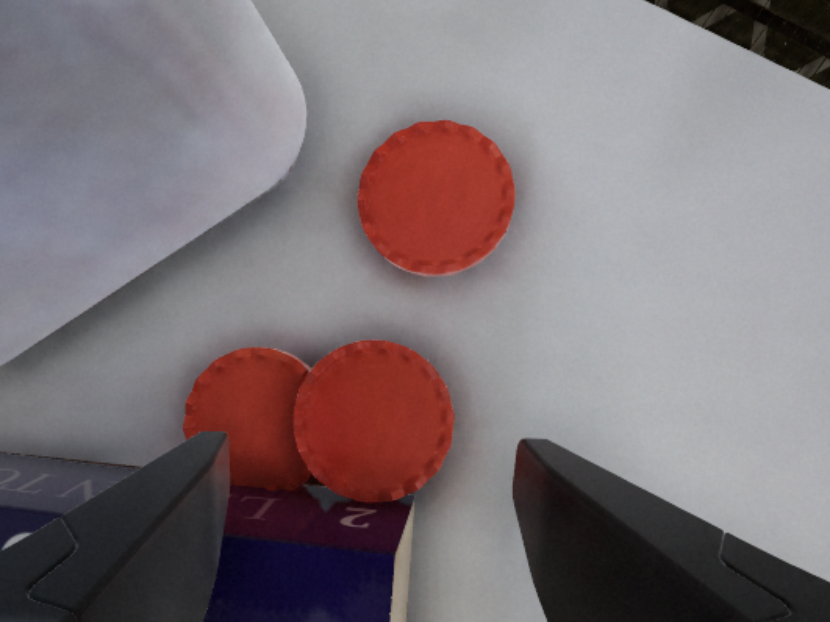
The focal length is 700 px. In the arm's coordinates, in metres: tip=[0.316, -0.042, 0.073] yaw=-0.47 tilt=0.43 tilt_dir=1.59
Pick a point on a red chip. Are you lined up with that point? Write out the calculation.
Red chip: at (357, 413)
Going straight down, the gripper lands at: (394, 444)
Offset right in the image ~ -0.008 m
Offset up in the image ~ 0.006 m
Image right, in the arm's axes = (cos(yaw), sin(yaw)) = (cos(-0.47), sin(-0.47)) = (0.892, -0.453)
Image up, in the arm's axes = (-sin(yaw), cos(yaw)) = (0.453, 0.892)
Move = offset right * image right + offset up * image up = -0.008 * (0.892, -0.453) + 0.006 * (0.453, 0.892) = (-0.004, 0.009) m
New position = tip + move = (0.316, -0.042) + (-0.004, 0.009) = (0.312, -0.033) m
Distance to move = sqrt((-0.004)**2 + 0.009**2) = 0.010 m
Lined up (within 0.02 m)? 0.010 < 0.02, so yes
